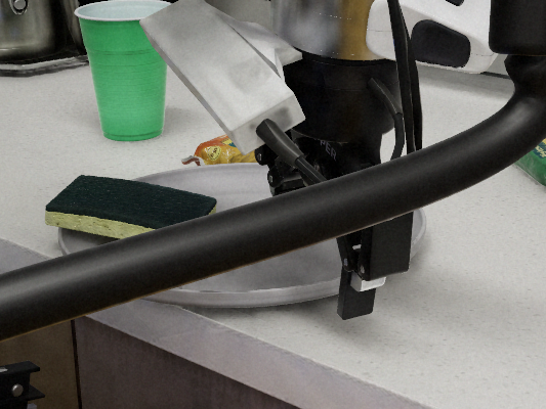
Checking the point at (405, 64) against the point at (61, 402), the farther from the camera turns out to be the point at (61, 402).
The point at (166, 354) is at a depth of 35.3 inches.
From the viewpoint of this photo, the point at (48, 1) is 56.9 inches away.
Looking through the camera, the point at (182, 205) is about 36.4 inches away.
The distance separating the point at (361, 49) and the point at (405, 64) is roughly 6.6 inches.
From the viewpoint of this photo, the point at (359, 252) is 28.7 inches away.
